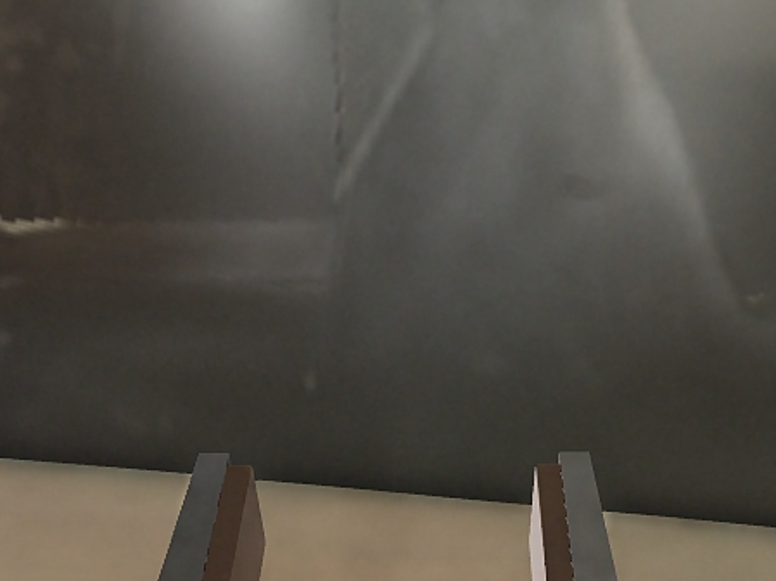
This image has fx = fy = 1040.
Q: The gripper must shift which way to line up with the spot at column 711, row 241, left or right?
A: Right.
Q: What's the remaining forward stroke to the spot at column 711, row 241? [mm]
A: 104 millimeters.
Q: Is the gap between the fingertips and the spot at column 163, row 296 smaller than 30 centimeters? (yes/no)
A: Yes.
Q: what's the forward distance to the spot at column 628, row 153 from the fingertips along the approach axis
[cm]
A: 11.7 centimeters.
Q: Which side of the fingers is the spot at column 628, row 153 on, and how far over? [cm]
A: Right: 4.7 centimeters.
